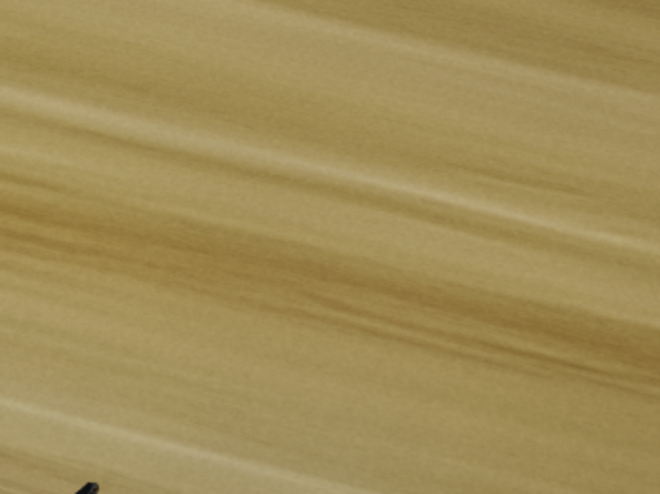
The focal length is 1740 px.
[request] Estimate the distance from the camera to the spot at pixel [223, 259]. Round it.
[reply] About 0.90 meters.
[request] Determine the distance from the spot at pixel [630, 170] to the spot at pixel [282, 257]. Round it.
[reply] Roughly 0.20 meters.
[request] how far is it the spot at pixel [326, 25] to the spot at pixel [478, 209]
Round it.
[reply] Roughly 0.16 meters.
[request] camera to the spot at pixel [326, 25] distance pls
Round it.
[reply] Somewhere near 1.00 meters.
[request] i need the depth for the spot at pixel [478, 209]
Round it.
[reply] 0.93 meters or so.
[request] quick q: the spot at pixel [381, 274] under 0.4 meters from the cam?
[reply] nope
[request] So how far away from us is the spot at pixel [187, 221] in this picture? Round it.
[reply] The camera is 0.91 meters from the spot at pixel [187, 221].
